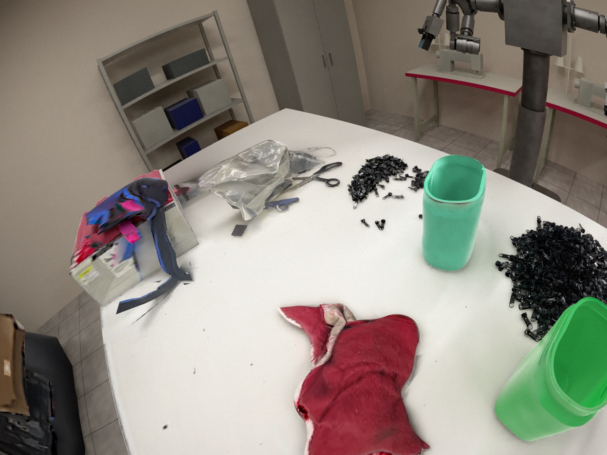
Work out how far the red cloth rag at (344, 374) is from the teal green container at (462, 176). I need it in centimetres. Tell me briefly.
Straight line: 47.7 centimetres.
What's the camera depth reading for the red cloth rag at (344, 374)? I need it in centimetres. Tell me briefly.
Close to 39.9 centimetres.
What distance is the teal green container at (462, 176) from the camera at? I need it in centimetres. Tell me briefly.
Close to 56.1 centimetres.
